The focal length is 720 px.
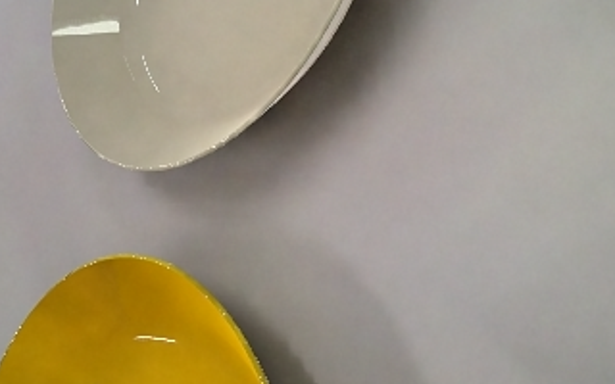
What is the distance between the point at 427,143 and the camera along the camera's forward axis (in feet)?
0.756

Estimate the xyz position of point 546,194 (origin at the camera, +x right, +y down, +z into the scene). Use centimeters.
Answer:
(6.8, 0.1, 19.9)

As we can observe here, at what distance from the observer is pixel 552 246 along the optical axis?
0.196 meters

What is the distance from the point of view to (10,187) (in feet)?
1.388

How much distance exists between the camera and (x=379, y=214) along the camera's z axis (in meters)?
0.240

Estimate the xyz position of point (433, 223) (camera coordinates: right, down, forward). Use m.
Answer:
(0.040, 0.010, 0.224)

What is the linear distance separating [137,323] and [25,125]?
0.577 ft

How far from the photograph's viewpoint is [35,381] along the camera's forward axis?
32.6cm

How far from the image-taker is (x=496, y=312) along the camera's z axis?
0.205 m

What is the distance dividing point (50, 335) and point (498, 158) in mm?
209

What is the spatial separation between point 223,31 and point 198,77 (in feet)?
0.076

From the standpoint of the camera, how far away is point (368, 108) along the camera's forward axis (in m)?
0.250

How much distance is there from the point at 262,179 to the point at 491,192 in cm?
10.1

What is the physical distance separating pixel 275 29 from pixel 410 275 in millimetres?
117

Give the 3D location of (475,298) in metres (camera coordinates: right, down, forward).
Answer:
(0.050, 0.031, 0.210)

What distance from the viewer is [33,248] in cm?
39.4

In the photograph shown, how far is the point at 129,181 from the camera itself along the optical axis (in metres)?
0.343
